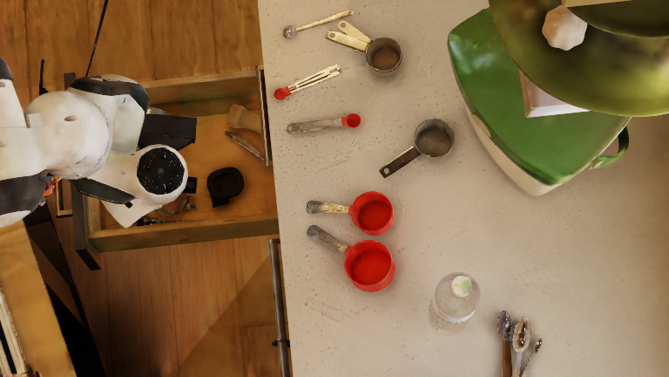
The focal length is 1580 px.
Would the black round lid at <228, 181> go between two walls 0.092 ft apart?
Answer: no
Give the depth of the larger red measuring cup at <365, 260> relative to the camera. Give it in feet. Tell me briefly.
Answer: In camera coordinates, the larger red measuring cup at <365, 260> has a depth of 7.8 ft.
